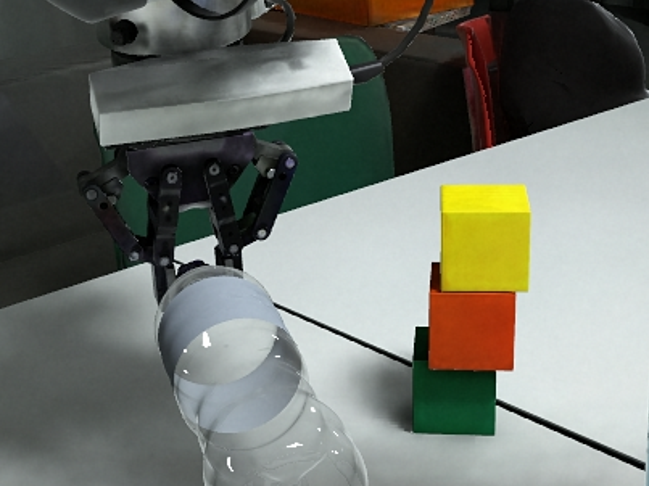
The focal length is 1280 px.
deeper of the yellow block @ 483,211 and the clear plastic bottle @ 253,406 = The yellow block
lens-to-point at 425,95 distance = 2159 millimetres
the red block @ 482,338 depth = 746 millimetres
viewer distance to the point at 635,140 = 1361 millimetres
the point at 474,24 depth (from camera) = 2061 millimetres
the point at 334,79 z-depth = 650 millimetres
